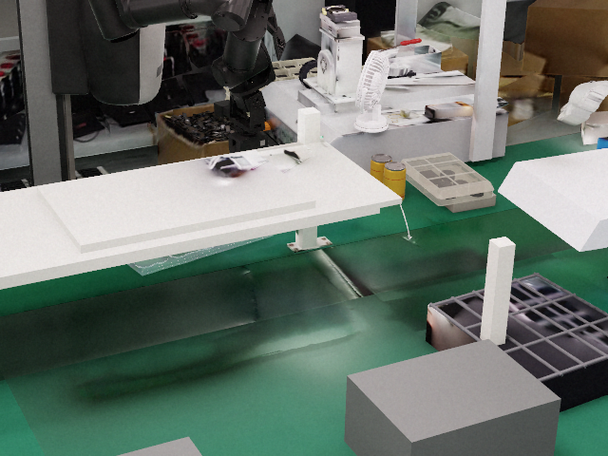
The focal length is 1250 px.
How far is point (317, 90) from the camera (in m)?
3.396
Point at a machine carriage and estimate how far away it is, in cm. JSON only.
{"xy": [343, 60], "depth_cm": 333.2}
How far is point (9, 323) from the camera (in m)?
2.616
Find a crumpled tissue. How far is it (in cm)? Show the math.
Position in the image: (584, 103)
Edges: (567, 124), (598, 80)
Size in the image = √((598 − 567)² + (124 − 80)²) = 54 px
True size ≈ 15.0 cm
Depth = focal length × true size / size in the image = 1250 × 15.0 / 54 = 347.2 cm
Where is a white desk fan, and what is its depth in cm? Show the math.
Position in the image: (370, 97)
Edges: (371, 132), (372, 50)
Size in the image = √((372 − 371)² + (132 − 50)²) = 82 px
True size ≈ 21.2 cm
Depth = focal length × true size / size in the image = 1250 × 21.2 / 82 = 323.2 cm
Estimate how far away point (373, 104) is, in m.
3.217
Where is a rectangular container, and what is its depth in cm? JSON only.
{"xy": [445, 179], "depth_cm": 316.5}
